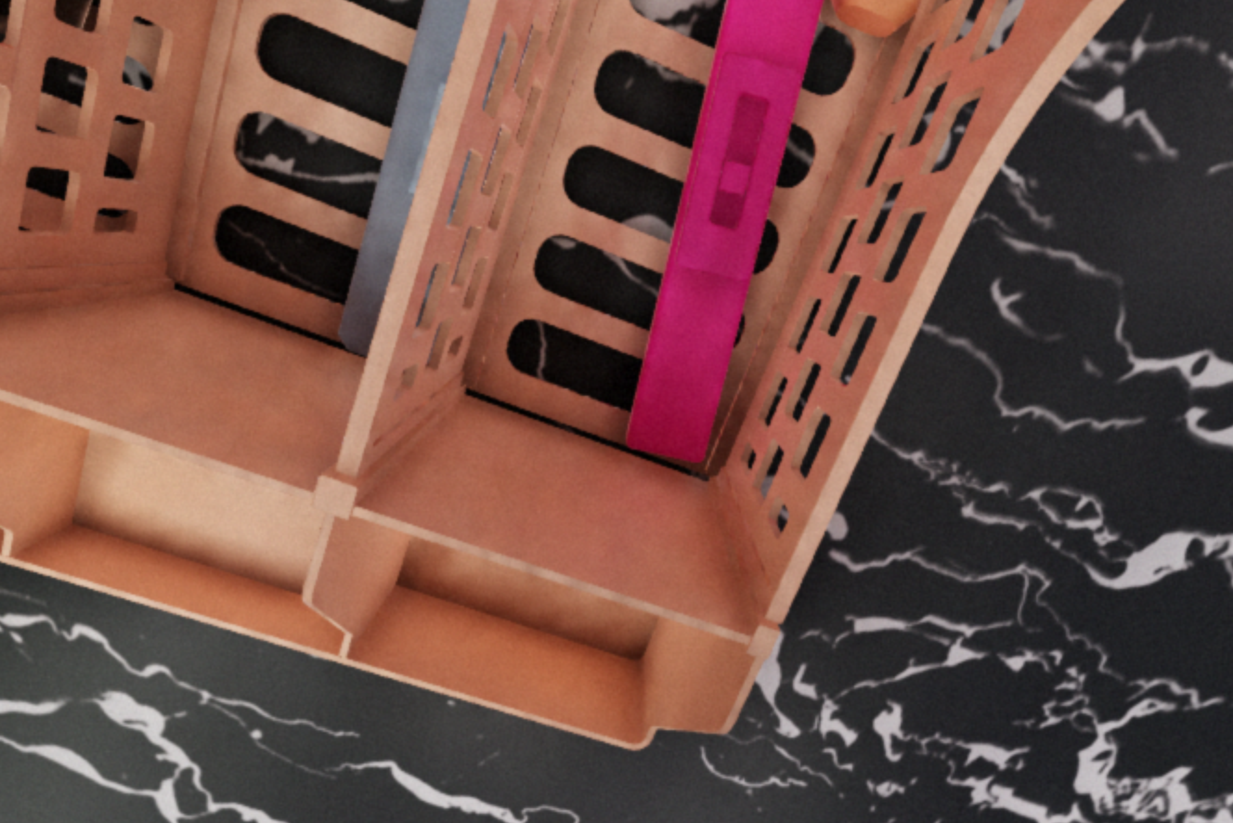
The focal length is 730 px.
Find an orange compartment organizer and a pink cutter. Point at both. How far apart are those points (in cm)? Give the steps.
Orange compartment organizer: at (15, 394), depth ≈ 11.6 cm
Pink cutter: at (764, 0), depth ≈ 17.0 cm
Difference across the image ≈ 15.8 cm
Depth difference = 17.0 - 11.6 = 5.4 cm
Straight-line distance = √(difference across the image² + depth difference²) = √(15.8² + 5.4²) = 16.7 cm
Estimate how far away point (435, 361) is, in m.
0.17
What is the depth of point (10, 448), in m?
0.16
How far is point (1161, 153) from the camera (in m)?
0.20
